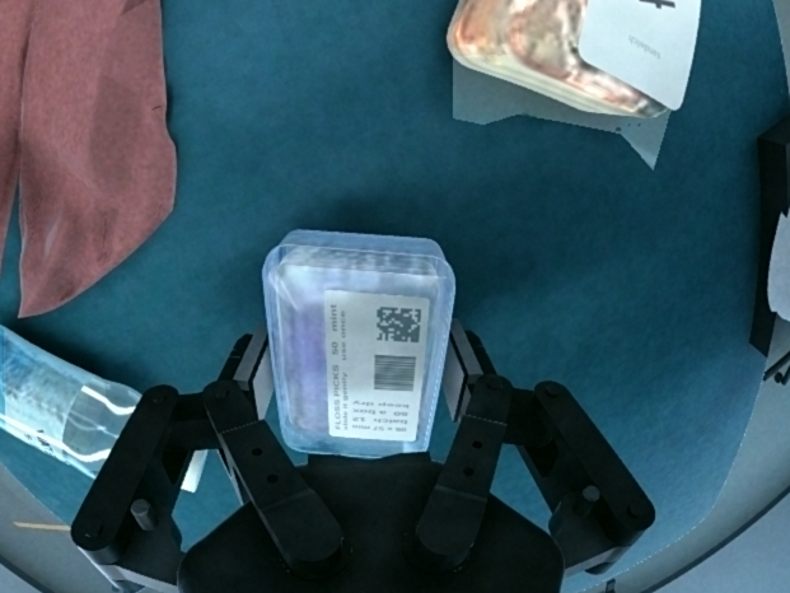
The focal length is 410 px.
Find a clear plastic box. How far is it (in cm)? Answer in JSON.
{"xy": [378, 354], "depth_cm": 13.5}
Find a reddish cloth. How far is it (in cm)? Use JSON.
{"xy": [103, 134], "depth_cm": 14.0}
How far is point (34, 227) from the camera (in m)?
0.162
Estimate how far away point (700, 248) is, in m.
0.174
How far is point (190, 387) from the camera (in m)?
0.203
